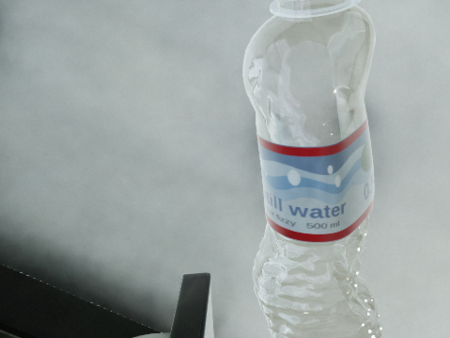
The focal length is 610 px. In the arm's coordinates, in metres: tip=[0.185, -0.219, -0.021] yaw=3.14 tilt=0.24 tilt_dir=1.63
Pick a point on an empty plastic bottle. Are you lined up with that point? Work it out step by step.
Empty plastic bottle: pixel (302, 275)
Where the gripper would land: (321, 215)
Gap right in the picture ≈ -0.004 m
Gap up in the picture ≈ -0.032 m
Picture right, in the arm's axes = (cos(yaw), sin(yaw)) = (cos(3.14), sin(3.14)) = (-1.000, 0.002)
Picture up, in the arm's axes = (-sin(yaw), cos(yaw)) = (-0.002, -1.000)
Move = gap right × picture right + gap up × picture up = -0.004 × (-1.000, 0.002) + (-0.032) × (-0.002, -1.000) = (0.004, 0.032) m
Target = tip + move = (0.185, -0.219) + (0.004, 0.032) = (0.189, -0.187) m
Distance to move = √(0.004² + 0.032²) = 0.032 m
Lined up (within 0.02 m)? 0.032 ≥ 0.02, so no
